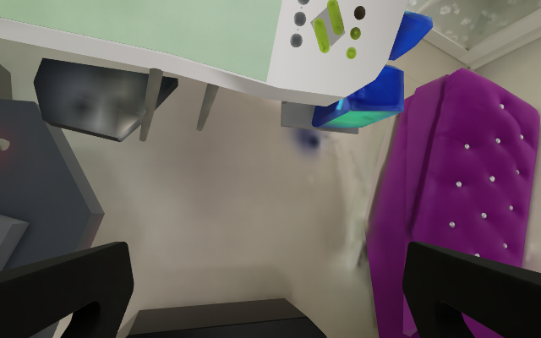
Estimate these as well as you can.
(1) Which way is the grey metal fixture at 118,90 from the hand, and how far along each of the hand's axes? Measure in inches. Answer in a sentence.
Solution: Seen from the gripper's frame, the fingertips reach the grey metal fixture by moving 6.3 inches left, 1.2 inches up and 10.2 inches forward.
(2) Which way is point 133,21 from the hand, and how far along each of the hand's axes? Measure in inches. Answer in a sentence.
Solution: Seen from the gripper's frame, the fingertips reach point 133,21 by moving 4.4 inches left, 3.5 inches up and 8.1 inches forward.
(3) Which way is the dental tray table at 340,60 from the hand, and how far along each of the hand's axes? Measure in inches. Answer in a sentence.
Solution: Seen from the gripper's frame, the fingertips reach the dental tray table by moving 2.8 inches right, 2.4 inches up and 10.1 inches forward.
(4) Which way is point 305,63 from the hand, and how far along each of the hand's axes? Measure in inches. Answer in a sentence.
Solution: Seen from the gripper's frame, the fingertips reach point 305,63 by moving 1.4 inches right, 2.3 inches up and 9.7 inches forward.
(5) Which way is point 147,76 from the hand, and how far along each of the hand's axes? Measure in inches. Answer in a sentence.
Solution: Seen from the gripper's frame, the fingertips reach point 147,76 by moving 5.2 inches left, 1.8 inches up and 10.6 inches forward.
